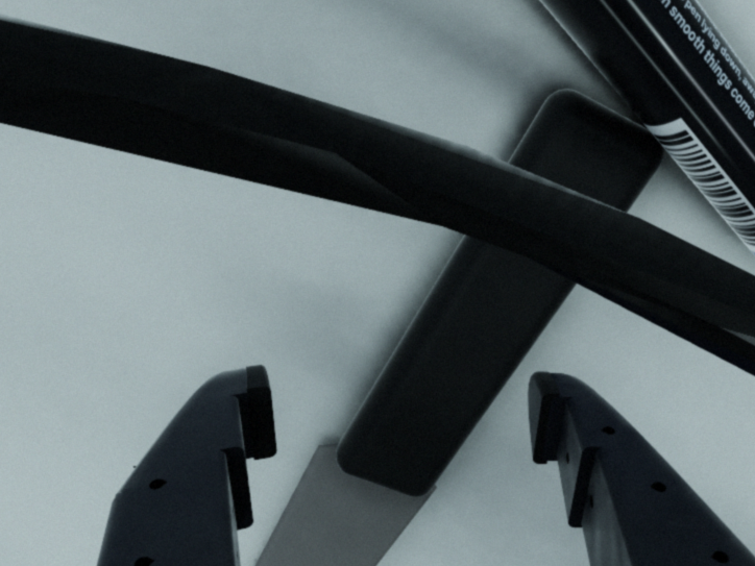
Operator: Could you estimate how far the marker @ (656, 70) is from the camera, in cm?
Robot: about 10.1 cm
Operator: in the cam frame, jaws up or down toward the marker @ (656, 70)
Robot: up
Operator: to reach the marker @ (656, 70) do the jaws go right?
Robot: yes
Operator: Compute the lateral displacement of the knife @ (436, 401) from the center of the fingertips. (in cm)
Robot: 0.1 cm left
Operator: Up or down, and how much, to bring the fingers in line with the knife @ (436, 401) in the wrist camera picture, in cm?
Robot: 2.5 cm down
Operator: Robot, how far forward along the approach axis is the knife @ (436, 401) from your fingertips, in cm?
Robot: about 2.4 cm
